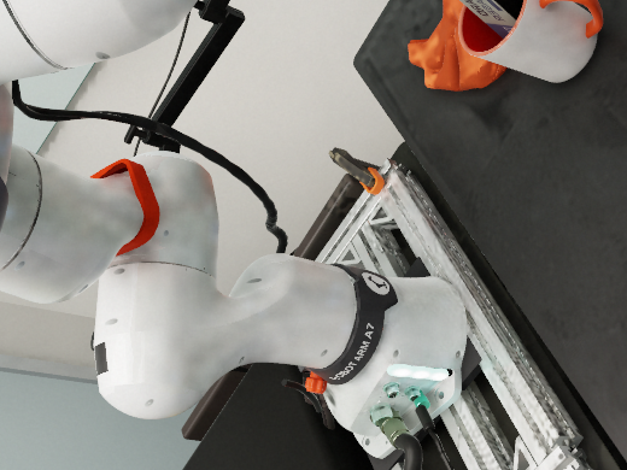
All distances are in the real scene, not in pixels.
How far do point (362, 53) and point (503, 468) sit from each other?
0.65 metres

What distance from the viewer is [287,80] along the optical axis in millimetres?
2221

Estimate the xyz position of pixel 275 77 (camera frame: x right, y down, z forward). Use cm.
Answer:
(-9.3, -38.1, 220.9)

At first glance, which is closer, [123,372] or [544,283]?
[123,372]

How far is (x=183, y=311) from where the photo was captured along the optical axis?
78.1 centimetres

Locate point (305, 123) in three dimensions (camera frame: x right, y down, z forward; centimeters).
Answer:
(-2.1, -29.0, 236.6)

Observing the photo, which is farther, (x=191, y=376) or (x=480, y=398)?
(x=480, y=398)

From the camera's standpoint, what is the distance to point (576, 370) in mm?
854

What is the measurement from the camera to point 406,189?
1.10 metres

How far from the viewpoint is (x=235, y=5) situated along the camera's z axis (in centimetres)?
200.4

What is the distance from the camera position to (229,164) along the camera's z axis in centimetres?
81.4

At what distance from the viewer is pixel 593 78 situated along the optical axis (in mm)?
922

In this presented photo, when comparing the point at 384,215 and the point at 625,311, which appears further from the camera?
the point at 384,215

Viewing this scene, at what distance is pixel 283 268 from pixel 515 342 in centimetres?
25.8

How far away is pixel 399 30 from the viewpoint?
122.1 cm

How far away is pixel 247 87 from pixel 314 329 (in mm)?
1438

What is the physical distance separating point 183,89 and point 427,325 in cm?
50.6

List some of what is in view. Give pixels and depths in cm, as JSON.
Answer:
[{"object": "thin black cord", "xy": [429, 428], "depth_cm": 92.6}]
